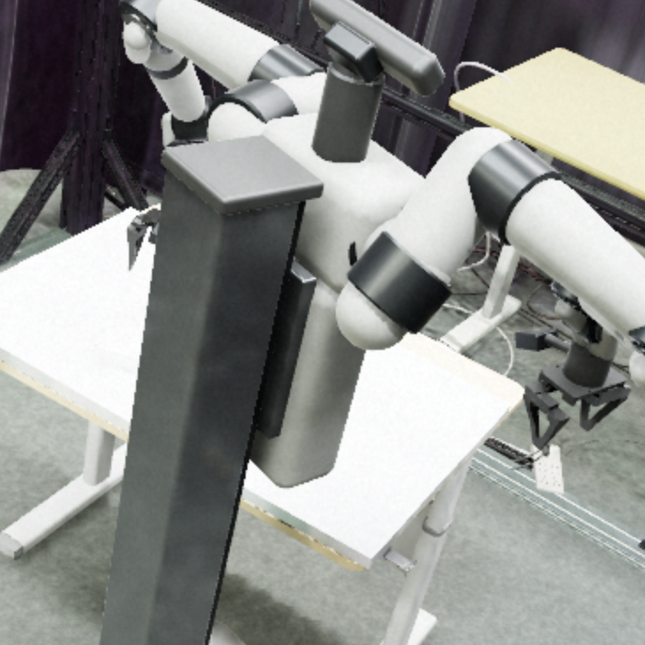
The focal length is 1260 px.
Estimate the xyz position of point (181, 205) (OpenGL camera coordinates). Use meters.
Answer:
(-0.140, 0.115, -1.283)

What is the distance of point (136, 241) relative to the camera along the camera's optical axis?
1.968 m

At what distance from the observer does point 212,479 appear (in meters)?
1.456

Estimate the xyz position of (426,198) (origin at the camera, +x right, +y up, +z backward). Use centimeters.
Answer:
(10.4, 12.2, -126.7)

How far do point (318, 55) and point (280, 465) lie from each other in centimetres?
154.6

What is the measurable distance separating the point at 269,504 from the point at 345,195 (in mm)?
607

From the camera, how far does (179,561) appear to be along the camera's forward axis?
4.932ft

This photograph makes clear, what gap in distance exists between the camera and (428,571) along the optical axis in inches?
88.03

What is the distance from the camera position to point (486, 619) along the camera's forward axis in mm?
2565

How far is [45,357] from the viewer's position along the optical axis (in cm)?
193.6

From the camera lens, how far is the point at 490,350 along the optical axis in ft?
11.270

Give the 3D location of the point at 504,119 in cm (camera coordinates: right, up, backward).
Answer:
(41.1, 45.5, -288.4)

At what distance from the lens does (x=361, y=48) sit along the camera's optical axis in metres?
1.269

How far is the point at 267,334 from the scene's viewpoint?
1.374 metres

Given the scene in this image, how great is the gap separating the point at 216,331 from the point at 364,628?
4.327ft
